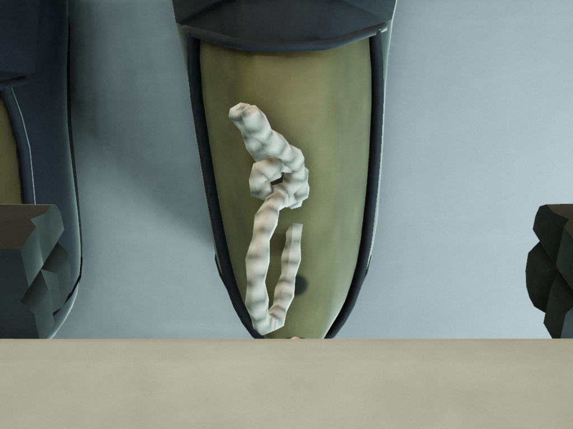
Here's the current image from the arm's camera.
Where is the surface at column 192, row 69 left-right relative to the gripper fingers, and how far?

left 3.1 centimetres

how far left or right do the fingers have to go to be in line with the surface at column 33, row 74

left 8.4 centimetres

am I lined up on the surface at column 54, row 114 to within 5 centimetres
(yes/no)

no

How much distance separates the camera from the surface at column 33, row 74?

22.1 centimetres

